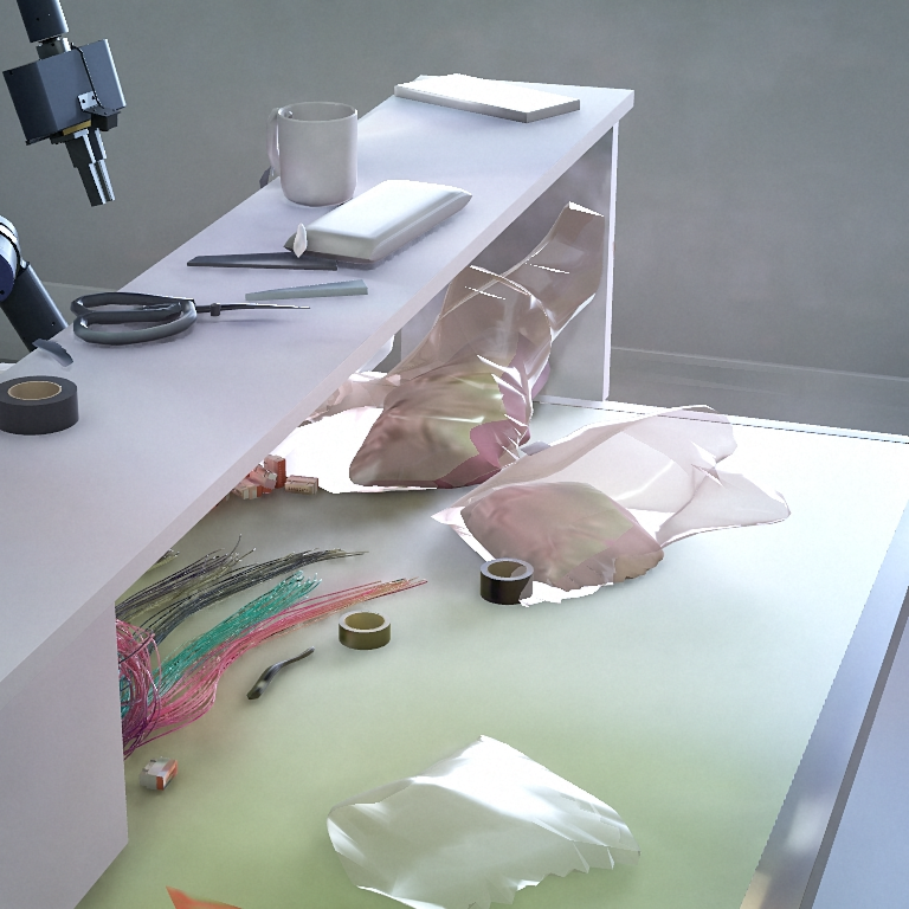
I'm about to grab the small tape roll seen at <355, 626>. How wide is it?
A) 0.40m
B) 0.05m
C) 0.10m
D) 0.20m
B
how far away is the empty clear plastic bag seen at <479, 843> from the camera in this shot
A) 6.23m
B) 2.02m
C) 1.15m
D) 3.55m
B
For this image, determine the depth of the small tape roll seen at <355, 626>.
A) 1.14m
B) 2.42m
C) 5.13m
B
